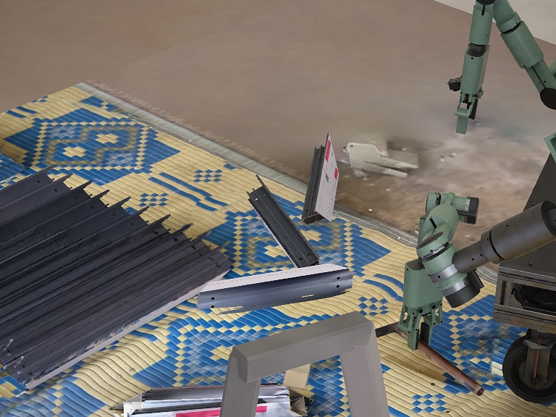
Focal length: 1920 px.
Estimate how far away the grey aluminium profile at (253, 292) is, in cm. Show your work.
Actual span ≈ 36.9 cm
Opposite edges: (197, 301), (352, 277)
Span in pixels = √((352 - 197)² + (301 - 277)²) = 157 px
Distance from the camera = focal length · actual span / span in pixels = 1920 · 36.9 / 157 = 451.3 cm
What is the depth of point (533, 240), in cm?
352.5
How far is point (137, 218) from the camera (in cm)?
449.7
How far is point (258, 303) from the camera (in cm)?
428.7
